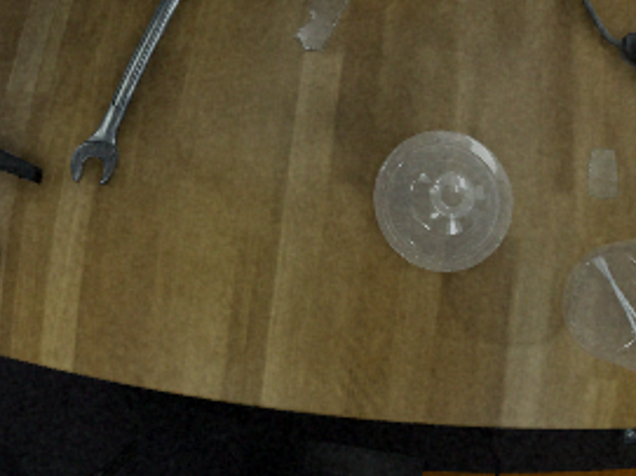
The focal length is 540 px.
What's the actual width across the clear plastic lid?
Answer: 92 millimetres
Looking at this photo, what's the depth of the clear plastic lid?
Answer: 329 millimetres
